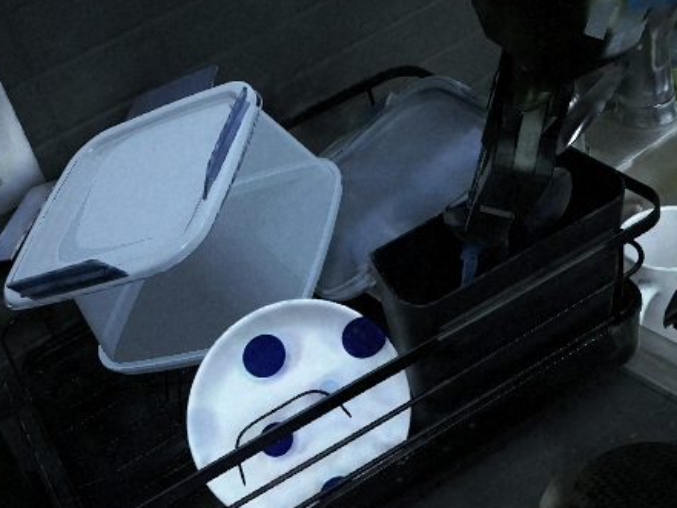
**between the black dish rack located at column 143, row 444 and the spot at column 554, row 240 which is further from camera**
black dish rack located at column 143, row 444

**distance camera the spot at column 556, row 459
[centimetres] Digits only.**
64.9

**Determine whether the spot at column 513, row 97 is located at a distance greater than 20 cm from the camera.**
Yes.

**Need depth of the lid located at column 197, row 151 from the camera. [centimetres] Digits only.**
67.1

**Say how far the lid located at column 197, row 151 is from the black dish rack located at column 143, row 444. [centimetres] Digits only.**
21.6

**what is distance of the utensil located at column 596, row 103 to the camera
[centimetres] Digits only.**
59.3

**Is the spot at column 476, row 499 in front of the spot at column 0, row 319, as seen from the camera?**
Yes.

